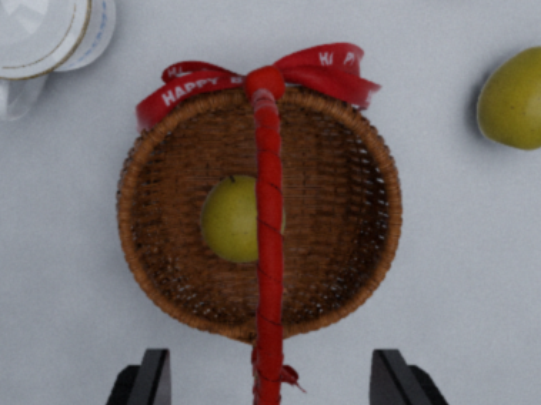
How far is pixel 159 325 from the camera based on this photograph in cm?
43.9

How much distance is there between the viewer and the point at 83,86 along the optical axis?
0.39 m

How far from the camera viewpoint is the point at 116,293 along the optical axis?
43.0 cm

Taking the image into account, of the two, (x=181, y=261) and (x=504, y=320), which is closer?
(x=181, y=261)

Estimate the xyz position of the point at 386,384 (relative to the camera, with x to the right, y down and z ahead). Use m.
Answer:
(0.033, 0.052, 0.152)

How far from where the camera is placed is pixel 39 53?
28.7 centimetres

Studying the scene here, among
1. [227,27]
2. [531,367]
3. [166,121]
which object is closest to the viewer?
[166,121]

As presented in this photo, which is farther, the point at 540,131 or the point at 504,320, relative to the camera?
the point at 504,320

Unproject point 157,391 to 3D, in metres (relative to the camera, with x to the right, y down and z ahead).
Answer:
(-0.030, 0.050, 0.138)

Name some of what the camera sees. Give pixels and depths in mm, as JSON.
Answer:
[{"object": "brown wicker basket", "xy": [291, 147], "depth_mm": 398}, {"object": "yellow green pear", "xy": [537, 111], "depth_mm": 359}]

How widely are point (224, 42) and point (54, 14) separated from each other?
0.14 meters

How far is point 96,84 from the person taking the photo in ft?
1.29

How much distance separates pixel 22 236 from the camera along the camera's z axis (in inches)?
16.36

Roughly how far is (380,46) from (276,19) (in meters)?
0.08

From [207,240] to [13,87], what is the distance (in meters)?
0.18

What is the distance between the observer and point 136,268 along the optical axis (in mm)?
330

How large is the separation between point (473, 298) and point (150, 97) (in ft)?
1.01

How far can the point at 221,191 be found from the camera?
362 millimetres
